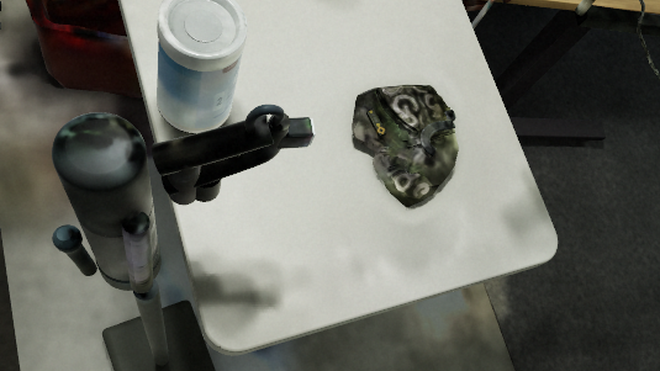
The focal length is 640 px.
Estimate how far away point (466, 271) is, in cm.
102.2
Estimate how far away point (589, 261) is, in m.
2.177
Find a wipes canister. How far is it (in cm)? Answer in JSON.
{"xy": [198, 101], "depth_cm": 85.8}
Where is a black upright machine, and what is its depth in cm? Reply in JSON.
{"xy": [110, 183], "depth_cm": 58.3}
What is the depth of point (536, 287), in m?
2.070
